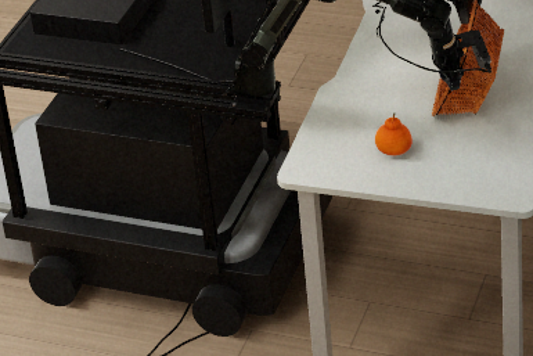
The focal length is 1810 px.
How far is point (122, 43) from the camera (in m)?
4.728
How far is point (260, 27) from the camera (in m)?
4.318
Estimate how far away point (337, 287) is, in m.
4.997
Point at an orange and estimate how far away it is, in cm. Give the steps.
Location: (385, 141)
Edge pixels: (381, 126), (407, 151)
Size in the image = √((407 − 381)² + (151 − 126)²) = 36 px
True size ≈ 8.3 cm
Distance = focal length × true size ÷ size in the image = 1810 × 8.3 ÷ 36 = 417.3 cm
